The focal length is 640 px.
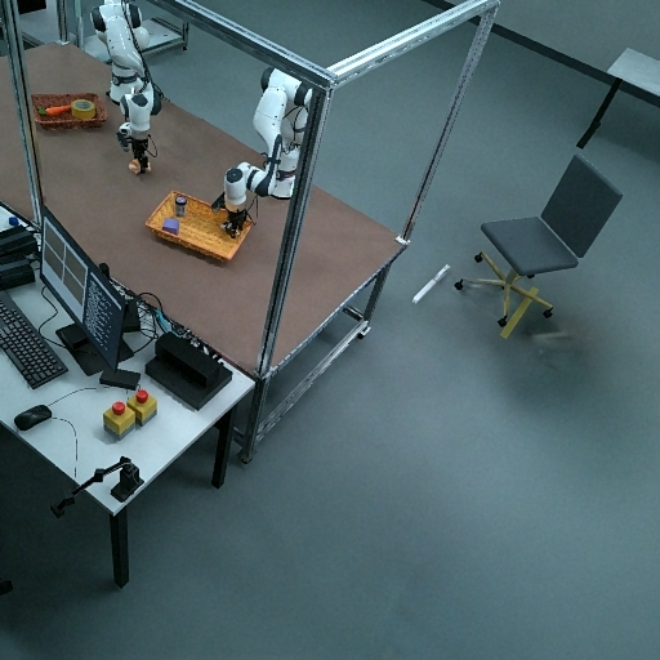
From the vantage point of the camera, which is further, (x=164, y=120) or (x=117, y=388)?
(x=164, y=120)

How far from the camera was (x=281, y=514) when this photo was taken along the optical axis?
2.828 m

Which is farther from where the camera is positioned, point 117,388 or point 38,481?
point 38,481

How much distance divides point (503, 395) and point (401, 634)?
150.2 cm

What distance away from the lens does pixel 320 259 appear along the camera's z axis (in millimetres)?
2901

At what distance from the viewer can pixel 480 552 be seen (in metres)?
2.910

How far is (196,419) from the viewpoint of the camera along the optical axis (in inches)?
86.72

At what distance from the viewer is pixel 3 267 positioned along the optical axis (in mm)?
2404

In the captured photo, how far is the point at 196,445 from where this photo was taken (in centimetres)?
297.3

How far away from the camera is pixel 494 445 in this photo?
10.979 feet

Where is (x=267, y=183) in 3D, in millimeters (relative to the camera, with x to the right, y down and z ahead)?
(-255, -596, 2611)

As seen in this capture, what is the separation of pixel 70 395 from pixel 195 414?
42.1cm

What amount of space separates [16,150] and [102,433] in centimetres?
163.0

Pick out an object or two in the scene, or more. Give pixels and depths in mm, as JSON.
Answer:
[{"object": "mouse", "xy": [38, 411], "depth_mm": 2057}, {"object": "emergency stop button", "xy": [116, 418], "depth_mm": 2033}, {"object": "basket", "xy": [194, 244], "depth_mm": 2687}, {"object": "black electronic equipment", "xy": [184, 375], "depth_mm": 2253}, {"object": "monitor", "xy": [68, 279], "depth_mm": 2168}, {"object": "keyboard", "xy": [19, 349], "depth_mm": 2215}]

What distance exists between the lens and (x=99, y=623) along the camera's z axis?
93.71 inches

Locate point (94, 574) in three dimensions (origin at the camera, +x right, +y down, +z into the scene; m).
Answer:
(-0.916, 0.951, 2.493)

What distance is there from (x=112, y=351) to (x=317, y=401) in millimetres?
1393

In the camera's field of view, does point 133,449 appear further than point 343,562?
No
